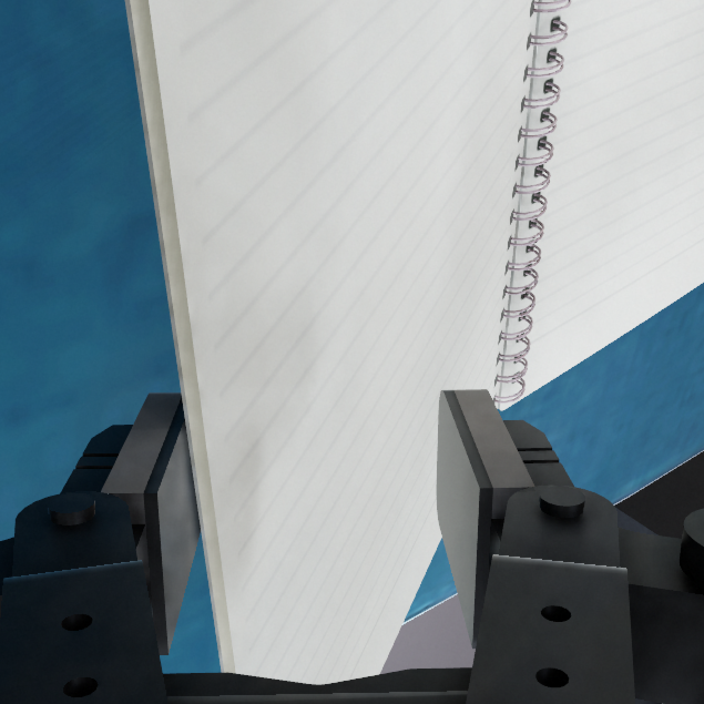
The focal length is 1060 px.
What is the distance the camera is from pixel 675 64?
338 mm

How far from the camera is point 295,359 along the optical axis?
0.168m

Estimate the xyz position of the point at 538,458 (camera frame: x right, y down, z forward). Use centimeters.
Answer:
(2.5, 1.4, 14.1)

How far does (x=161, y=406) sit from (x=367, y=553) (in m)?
0.102

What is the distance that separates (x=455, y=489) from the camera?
14.4cm

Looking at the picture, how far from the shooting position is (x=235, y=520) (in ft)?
0.522

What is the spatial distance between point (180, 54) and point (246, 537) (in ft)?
0.259

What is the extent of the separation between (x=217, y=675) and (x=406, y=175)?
0.424 ft

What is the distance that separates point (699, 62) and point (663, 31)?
0.029 m

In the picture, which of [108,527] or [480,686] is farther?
[108,527]

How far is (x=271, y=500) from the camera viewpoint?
172mm

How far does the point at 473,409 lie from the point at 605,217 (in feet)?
0.727

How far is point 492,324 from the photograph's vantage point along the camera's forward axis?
0.318 m

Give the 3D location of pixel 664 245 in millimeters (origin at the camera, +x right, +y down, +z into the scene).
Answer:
(115, -39, 389)

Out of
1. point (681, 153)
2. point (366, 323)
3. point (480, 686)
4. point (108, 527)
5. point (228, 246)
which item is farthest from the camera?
point (681, 153)

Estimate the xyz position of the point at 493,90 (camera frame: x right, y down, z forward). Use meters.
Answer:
(0.034, -0.062, 0.253)

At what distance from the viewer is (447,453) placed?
0.495ft

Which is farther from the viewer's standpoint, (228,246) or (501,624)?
(228,246)

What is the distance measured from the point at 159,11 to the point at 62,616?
0.061m

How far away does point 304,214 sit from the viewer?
0.158m

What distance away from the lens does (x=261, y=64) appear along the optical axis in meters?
0.134

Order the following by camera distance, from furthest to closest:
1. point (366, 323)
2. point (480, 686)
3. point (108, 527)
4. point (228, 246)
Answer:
point (366, 323), point (228, 246), point (108, 527), point (480, 686)

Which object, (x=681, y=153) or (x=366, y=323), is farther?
(x=681, y=153)
